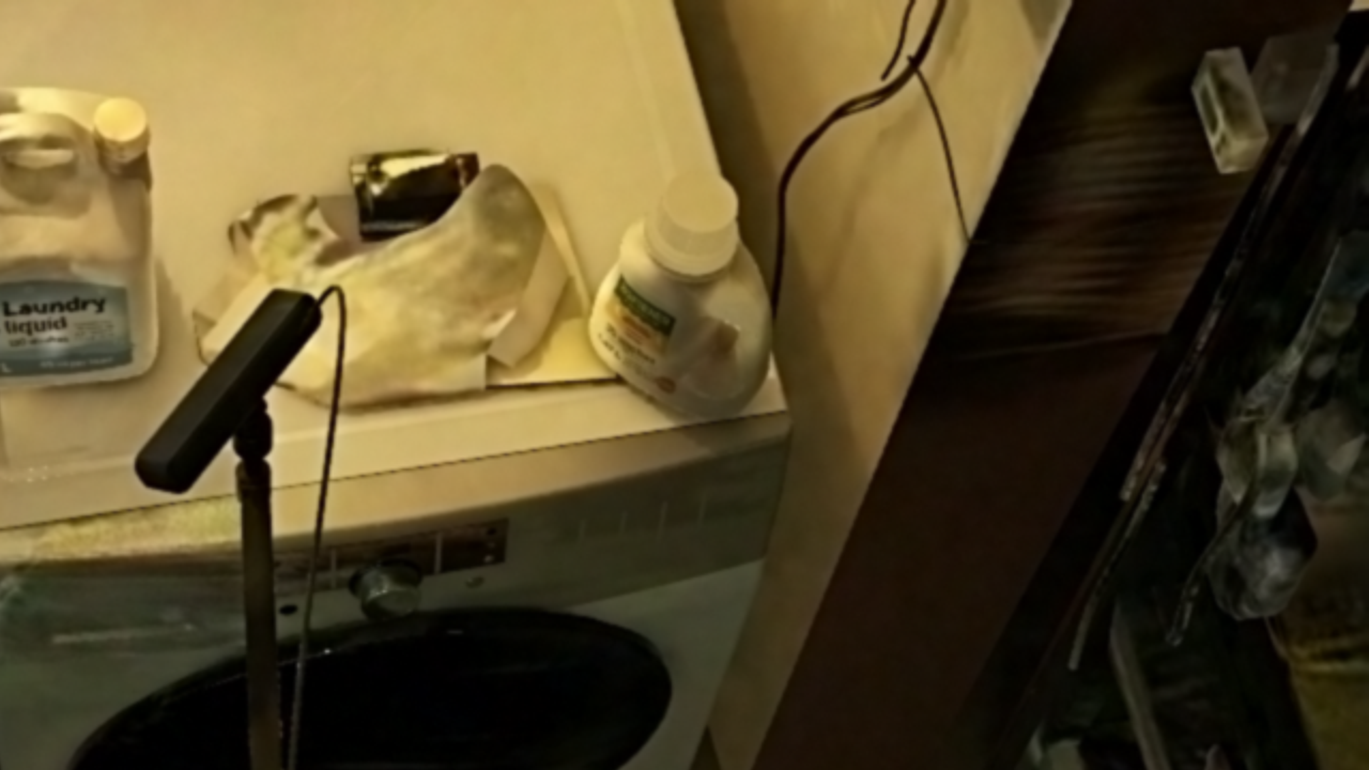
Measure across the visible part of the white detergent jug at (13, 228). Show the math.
True size ≈ 24.1 cm
Endpoints: (7, 87), (20, 386)
Size in pixels = sqrt((20 - 7)^2 + (386 - 87)^2) = 299 px
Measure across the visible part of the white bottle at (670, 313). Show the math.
True size ≈ 14.6 cm
Endpoints: (599, 292), (771, 344)
Size in pixels = sqrt((771 - 599)^2 + (344 - 292)^2) = 180 px
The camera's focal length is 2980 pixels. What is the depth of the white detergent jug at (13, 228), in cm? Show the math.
Depth = focal length * true size / size in pixels = 2980 * 24.1 / 299 = 240.2 cm
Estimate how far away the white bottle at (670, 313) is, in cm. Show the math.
Depth = focal length * true size / size in pixels = 2980 * 14.6 / 180 = 241.7 cm
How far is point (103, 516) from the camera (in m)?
2.352
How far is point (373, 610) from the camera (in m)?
2.427
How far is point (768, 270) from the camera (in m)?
2.854
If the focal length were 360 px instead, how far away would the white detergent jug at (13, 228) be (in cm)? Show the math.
Depth = focal length * true size / size in pixels = 360 * 24.1 / 299 = 29.0 cm
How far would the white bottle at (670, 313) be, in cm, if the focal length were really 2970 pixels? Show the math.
Depth = focal length * true size / size in pixels = 2970 * 14.6 / 180 = 240.9 cm
